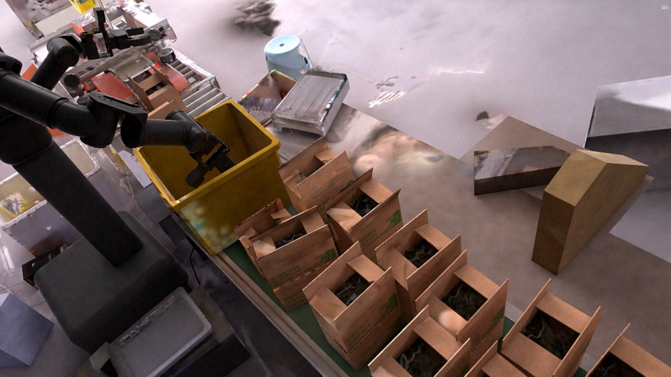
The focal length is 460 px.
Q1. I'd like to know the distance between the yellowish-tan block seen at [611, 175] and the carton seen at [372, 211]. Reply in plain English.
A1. As the crow flies, the yellowish-tan block seen at [611, 175] to the carton seen at [372, 211] is 0.61 m.

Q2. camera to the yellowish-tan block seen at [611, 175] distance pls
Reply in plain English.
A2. Seen from the camera, the yellowish-tan block seen at [611, 175] lies at a depth of 1.17 m.

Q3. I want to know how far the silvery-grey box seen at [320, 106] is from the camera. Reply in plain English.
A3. The distance between the lens and the silvery-grey box seen at [320, 106] is 1.96 m.

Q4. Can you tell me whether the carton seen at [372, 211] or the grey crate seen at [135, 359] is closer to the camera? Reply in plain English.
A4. Of the grey crate seen at [135, 359] and the carton seen at [372, 211], the one nearer the lens is the carton.

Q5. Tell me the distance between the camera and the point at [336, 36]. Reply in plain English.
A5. The point at [336, 36] lies at roughly 3.17 m from the camera.

